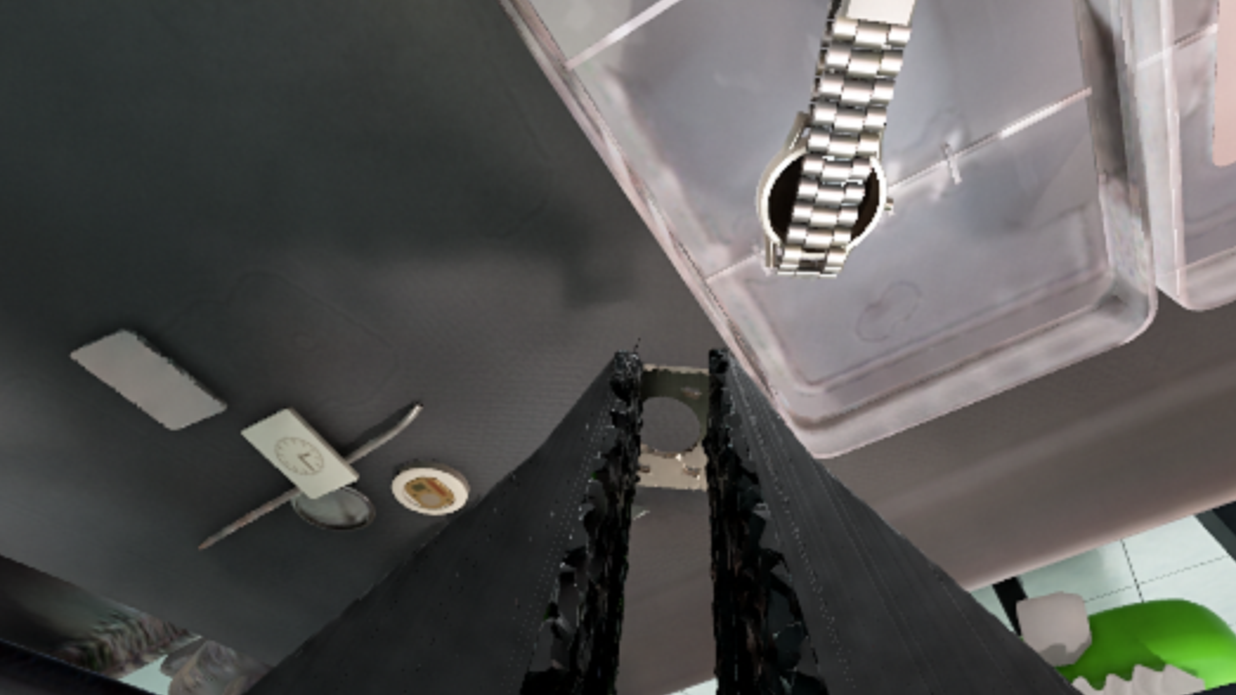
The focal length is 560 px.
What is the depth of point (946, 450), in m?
0.179
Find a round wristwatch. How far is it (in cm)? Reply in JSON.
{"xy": [814, 209], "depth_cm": 11.6}
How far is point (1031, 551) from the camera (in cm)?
18.0
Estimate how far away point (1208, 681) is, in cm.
79.5
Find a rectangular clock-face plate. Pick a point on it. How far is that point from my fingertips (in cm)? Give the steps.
Where the fingertips would meet: pixel (674, 381), depth ~ 10.1 cm
Rectangular clock-face plate: pixel (289, 429), depth ~ 15.5 cm
Ahead = object depth - fingertip depth = 15.5 - 10.1 = 5.4 cm
Right of the fingertips ~ -10.8 cm
Down from the fingertips ~ 2.0 cm
Straight-line distance = sqrt(ahead**2 + right**2 + down**2) = sqrt(5.4**2 + (-10.8)**2 + 2.0**2) = 12.2 cm
